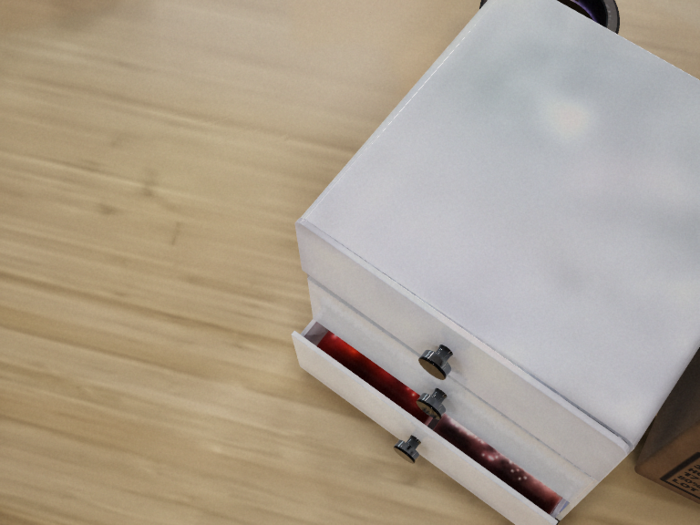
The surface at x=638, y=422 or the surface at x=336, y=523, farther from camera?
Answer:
The surface at x=336, y=523
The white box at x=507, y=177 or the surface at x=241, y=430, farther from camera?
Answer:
The surface at x=241, y=430
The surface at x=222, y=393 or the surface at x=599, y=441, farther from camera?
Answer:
The surface at x=222, y=393
